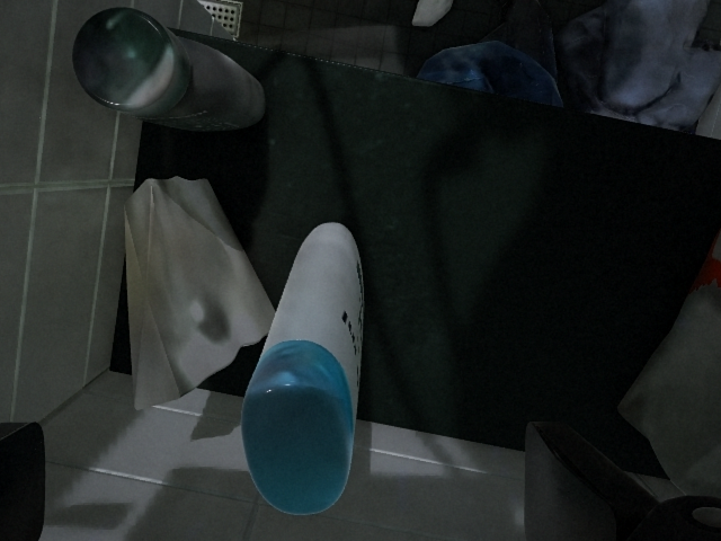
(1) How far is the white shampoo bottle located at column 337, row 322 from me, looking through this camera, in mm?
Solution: 189 mm
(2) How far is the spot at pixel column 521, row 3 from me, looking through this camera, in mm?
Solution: 1190 mm
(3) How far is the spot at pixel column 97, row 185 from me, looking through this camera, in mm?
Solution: 307 mm
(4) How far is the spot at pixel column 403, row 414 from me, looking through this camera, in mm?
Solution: 377 mm
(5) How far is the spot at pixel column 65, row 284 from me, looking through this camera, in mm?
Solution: 292 mm
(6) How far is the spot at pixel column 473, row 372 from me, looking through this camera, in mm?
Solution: 372 mm
